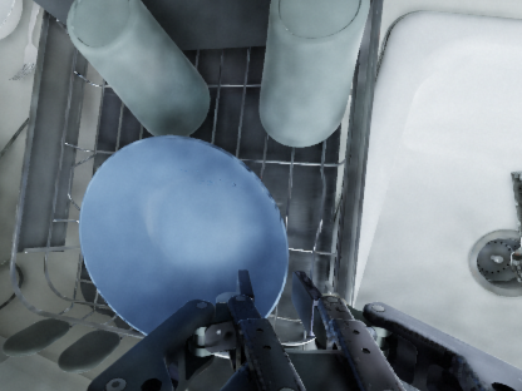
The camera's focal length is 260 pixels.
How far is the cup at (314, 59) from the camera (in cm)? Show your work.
Physical size ~ 6.1 cm
Edges: (265, 54), (355, 64)
Size in pixels = sqrt((355 - 265)**2 + (64 - 54)**2) = 91 px
Depth = focal length * physical size / size in pixels = 260 * 6.1 / 91 = 17.4 cm
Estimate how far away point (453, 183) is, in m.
0.449
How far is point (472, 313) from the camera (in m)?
0.434
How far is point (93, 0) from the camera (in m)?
0.181
